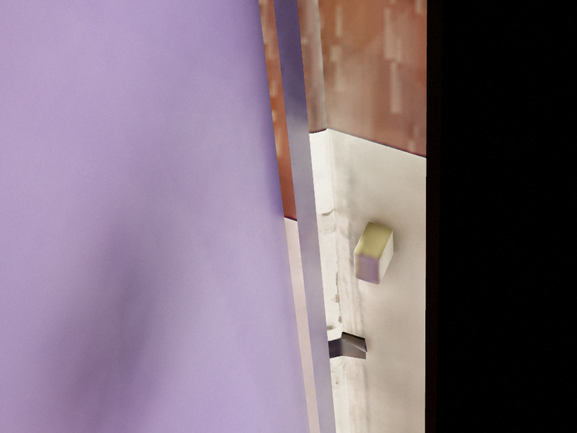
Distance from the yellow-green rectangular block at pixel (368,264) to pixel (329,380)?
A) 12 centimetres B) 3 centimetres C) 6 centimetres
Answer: A
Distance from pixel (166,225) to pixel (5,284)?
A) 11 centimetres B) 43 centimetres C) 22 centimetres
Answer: A
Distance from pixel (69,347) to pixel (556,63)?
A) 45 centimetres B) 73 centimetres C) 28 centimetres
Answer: A
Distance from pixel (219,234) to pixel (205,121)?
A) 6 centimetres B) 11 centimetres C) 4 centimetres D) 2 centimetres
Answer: A
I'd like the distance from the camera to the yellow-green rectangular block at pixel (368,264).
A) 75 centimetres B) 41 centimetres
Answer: A
